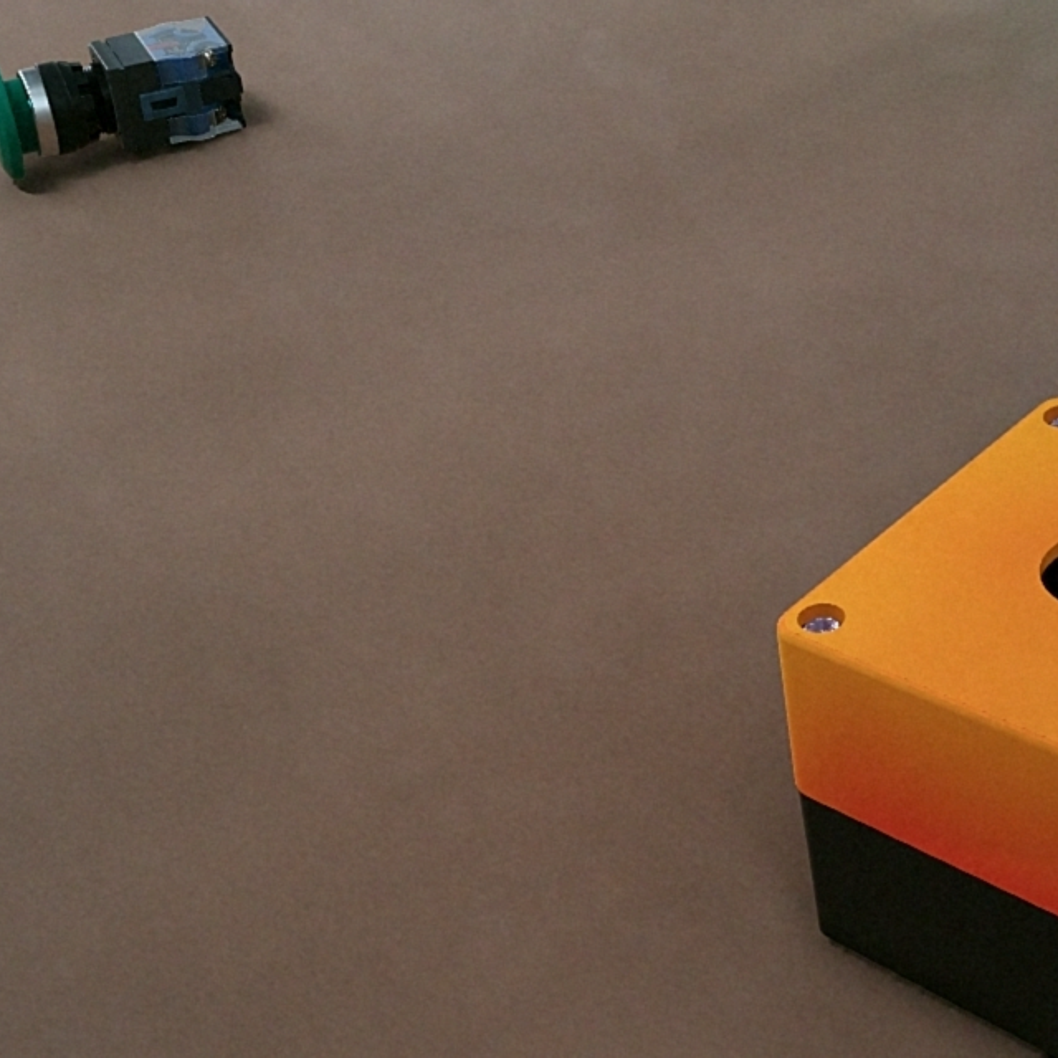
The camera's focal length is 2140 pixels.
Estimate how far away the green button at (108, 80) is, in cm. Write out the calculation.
Actual span ≈ 3.9 cm
Opposite edges: (99, 39), (124, 150)
Apparent span = √((124 - 99)² + (150 - 39)²) = 114 px
Depth = focal length × actual span / apparent span = 2140 × 3.9 / 114 = 73.2 cm
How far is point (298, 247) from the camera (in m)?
0.62
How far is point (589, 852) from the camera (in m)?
0.39
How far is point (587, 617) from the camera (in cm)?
44.5
